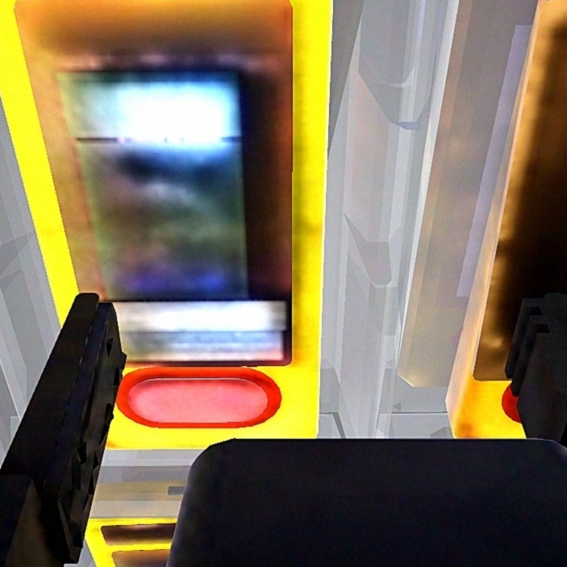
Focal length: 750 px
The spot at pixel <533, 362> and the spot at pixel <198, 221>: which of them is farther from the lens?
spot at pixel <198, 221>
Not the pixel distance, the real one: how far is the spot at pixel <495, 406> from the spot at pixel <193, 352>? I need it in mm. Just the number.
74
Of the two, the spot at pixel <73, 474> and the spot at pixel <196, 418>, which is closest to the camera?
spot at pixel <73, 474>
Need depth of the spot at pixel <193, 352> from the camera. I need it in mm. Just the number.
169
